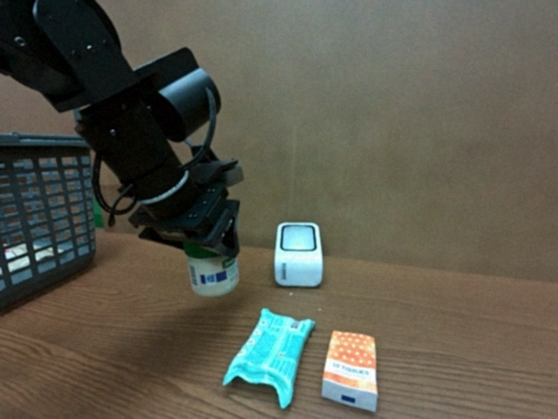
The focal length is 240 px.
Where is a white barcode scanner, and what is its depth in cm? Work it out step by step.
Location: (300, 246)
Endpoints: (275, 254), (321, 254)
Span in the image = 321 − 275 = 46 px
Physical span ≈ 8.5 cm
Distance from the camera = focal length × physical span / span in the image = 240 × 8.5 / 46 = 44.3 cm
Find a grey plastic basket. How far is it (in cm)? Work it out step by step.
Location: (46, 273)
Endpoints: (48, 134), (48, 288)
Span in the image = 288 − 134 = 154 px
Physical span ≈ 27.5 cm
Distance from the camera = focal length × physical span / span in the image = 240 × 27.5 / 154 = 42.9 cm
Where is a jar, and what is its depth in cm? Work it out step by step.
Location: (213, 279)
Endpoints: (190, 276), (238, 275)
Span in the image = √((238 − 190)² + (276 − 275)²) = 48 px
Physical span ≈ 6.3 cm
Distance from the camera = focal length × physical span / span in the image = 240 × 6.3 / 48 = 31.5 cm
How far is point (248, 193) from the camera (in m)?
0.602
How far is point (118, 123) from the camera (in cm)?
18.5
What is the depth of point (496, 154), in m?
0.434
